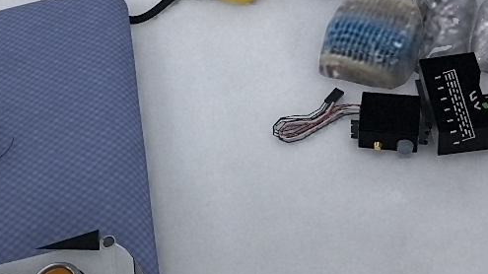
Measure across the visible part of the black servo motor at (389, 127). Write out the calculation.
True size: about 4.1 cm
Edges: (388, 149), (392, 93)
Size in pixels = sqrt((392 - 388)^2 + (149 - 93)^2) = 56 px
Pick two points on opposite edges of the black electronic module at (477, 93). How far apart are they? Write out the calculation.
True size: about 7.4 cm
Edges: (471, 52), (485, 149)
Size in pixels = sqrt((485 - 471)^2 + (149 - 52)^2) = 98 px
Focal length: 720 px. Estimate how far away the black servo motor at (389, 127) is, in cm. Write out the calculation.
Depth = focal length * true size / size in pixels = 720 * 4.1 / 56 = 52.7 cm
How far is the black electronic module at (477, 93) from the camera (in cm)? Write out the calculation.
Depth = focal length * true size / size in pixels = 720 * 7.4 / 98 = 54.4 cm
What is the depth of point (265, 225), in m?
0.511
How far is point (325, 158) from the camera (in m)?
0.540
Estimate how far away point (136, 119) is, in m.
0.572
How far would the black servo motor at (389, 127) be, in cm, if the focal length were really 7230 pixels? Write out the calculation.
Depth = focal length * true size / size in pixels = 7230 * 4.1 / 56 = 529.3 cm
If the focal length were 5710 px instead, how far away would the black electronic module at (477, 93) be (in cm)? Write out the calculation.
Depth = focal length * true size / size in pixels = 5710 * 7.4 / 98 = 431.2 cm
